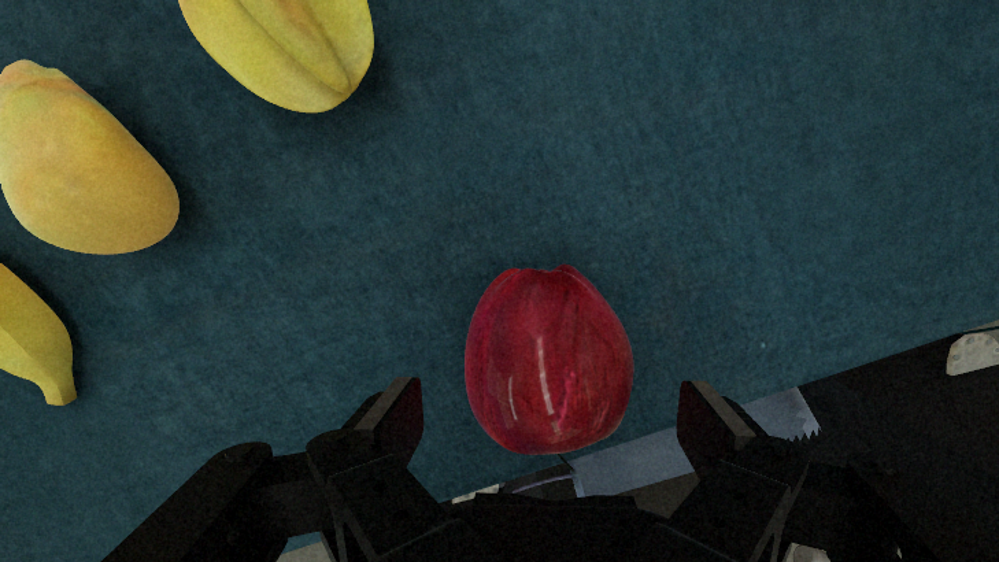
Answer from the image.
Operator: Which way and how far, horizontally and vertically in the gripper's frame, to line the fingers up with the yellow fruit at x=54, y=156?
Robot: Left 0.191 m, then up 0.082 m.
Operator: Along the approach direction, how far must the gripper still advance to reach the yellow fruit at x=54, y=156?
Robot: ~0.035 m.
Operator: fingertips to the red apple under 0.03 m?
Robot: Yes.
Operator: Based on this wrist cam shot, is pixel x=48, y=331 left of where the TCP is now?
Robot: Yes.
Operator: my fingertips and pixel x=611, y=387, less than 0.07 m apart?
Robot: Yes.
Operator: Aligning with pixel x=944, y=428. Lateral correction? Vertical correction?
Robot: Right 0.318 m, then down 0.108 m.
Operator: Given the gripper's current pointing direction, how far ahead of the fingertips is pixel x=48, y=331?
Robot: ~0.078 m.
